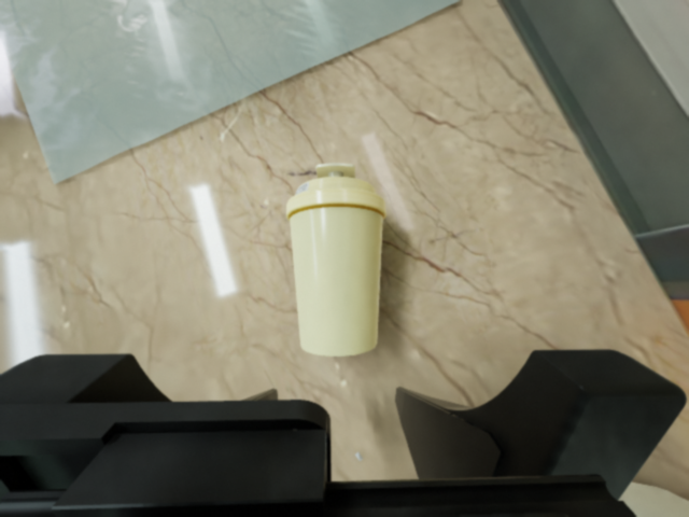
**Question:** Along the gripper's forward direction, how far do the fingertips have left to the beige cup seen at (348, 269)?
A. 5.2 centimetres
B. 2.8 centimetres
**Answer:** A. 5.2 centimetres

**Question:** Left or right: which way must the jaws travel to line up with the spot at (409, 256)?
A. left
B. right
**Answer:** B. right

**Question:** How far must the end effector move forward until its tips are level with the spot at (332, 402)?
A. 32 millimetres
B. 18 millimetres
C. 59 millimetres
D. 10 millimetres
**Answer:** C. 59 millimetres

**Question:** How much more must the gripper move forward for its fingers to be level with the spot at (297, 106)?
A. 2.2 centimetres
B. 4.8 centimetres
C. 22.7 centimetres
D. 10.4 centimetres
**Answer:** C. 22.7 centimetres

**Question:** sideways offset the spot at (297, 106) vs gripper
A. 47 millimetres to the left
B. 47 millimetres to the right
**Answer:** A. 47 millimetres to the left

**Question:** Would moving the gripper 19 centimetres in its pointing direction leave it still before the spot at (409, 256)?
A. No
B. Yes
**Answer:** A. No

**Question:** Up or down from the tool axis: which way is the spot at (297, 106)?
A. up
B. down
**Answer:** A. up

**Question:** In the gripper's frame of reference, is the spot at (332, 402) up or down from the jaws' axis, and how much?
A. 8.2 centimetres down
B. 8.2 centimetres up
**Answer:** A. 8.2 centimetres down

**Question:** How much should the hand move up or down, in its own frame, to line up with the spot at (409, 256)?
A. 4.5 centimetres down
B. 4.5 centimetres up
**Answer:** B. 4.5 centimetres up

